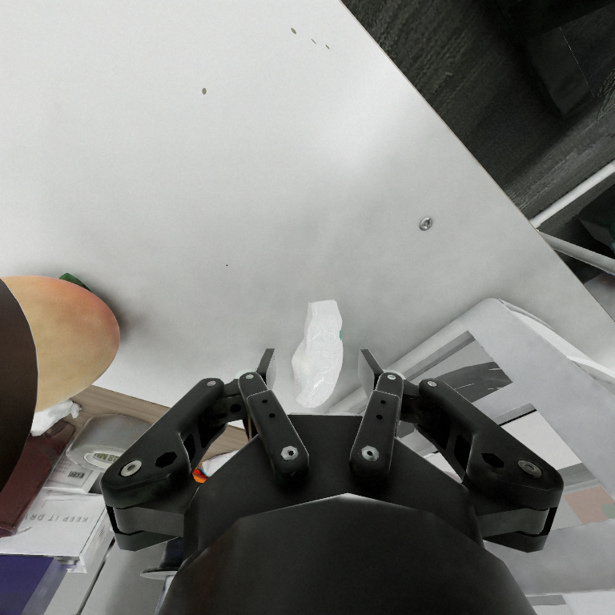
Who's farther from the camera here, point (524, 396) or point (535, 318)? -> point (535, 318)
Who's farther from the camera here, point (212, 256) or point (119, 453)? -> point (119, 453)
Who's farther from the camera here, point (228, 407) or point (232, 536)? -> point (228, 407)
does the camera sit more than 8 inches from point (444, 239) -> No.
